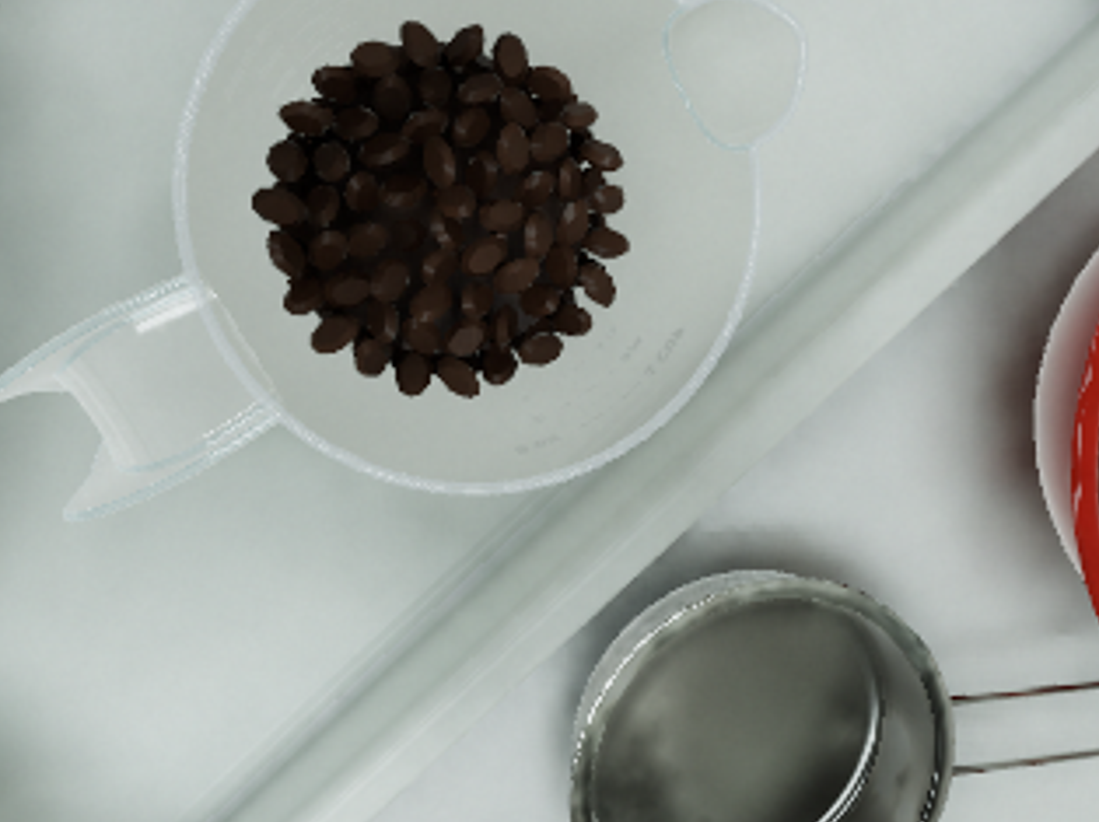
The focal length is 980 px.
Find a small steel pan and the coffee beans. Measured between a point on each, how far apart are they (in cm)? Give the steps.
Small steel pan: pixel (848, 785), depth ≈ 26.4 cm
Coffee beans: pixel (386, 239), depth ≈ 18.9 cm
Gap in the image plane ≈ 17.7 cm
Depth gap = 26.4 - 18.9 = 7.5 cm
Total distance = √(gap in the image plane² + depth gap²) = √(17.7² + 7.5²) = 19.2 cm
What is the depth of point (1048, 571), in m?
0.27
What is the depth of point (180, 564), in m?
0.22
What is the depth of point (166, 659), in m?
0.22
